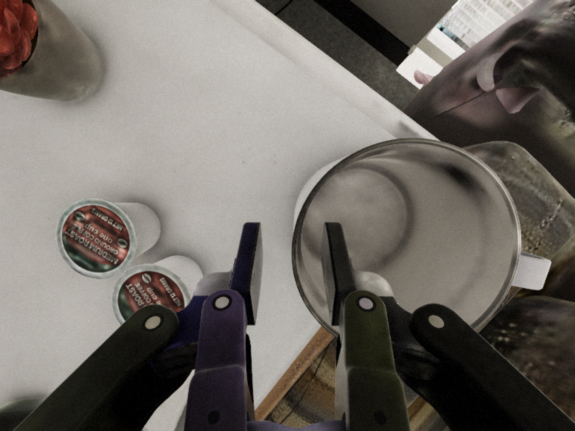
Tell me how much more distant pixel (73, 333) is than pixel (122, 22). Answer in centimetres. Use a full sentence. The front-to-back separation from pixel (122, 22) back to pixel (73, 333) is 3.2 cm.
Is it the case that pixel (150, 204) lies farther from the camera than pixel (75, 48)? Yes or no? yes
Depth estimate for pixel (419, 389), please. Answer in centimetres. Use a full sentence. Seen from the camera, pixel (419, 389) lies at a depth of 8.4 cm.
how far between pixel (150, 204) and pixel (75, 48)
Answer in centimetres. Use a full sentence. The vector from pixel (150, 204) to pixel (75, 48) has a length of 10.4 cm.
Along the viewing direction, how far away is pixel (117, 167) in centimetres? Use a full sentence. In this image, the depth of pixel (117, 167) is roughly 20.7 cm.
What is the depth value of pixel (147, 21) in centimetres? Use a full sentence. In this image, the depth of pixel (147, 21) is roughly 19.4 cm.
